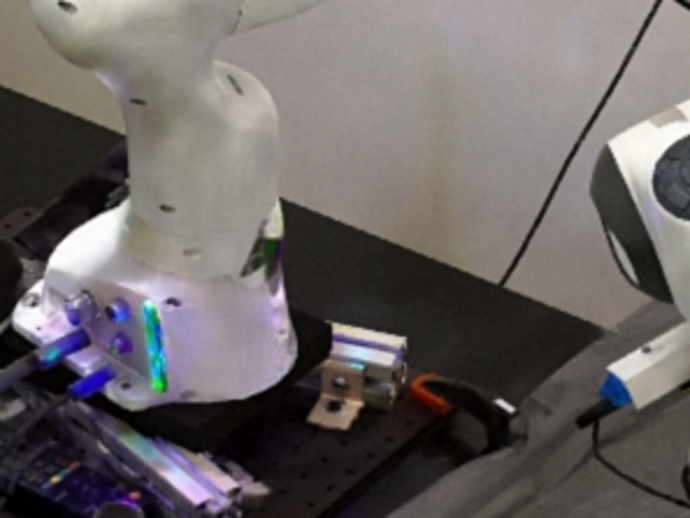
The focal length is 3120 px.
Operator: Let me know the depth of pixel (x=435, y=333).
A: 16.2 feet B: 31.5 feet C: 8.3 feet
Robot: C
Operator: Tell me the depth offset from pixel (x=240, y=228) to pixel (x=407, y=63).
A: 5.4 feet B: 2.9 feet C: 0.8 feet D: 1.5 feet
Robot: B
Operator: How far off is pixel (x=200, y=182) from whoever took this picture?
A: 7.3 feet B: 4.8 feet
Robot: A
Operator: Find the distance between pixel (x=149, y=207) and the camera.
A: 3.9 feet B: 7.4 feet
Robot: B
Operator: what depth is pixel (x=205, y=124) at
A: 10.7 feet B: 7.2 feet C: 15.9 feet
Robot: B
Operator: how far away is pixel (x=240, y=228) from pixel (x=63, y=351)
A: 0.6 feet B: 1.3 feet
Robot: A
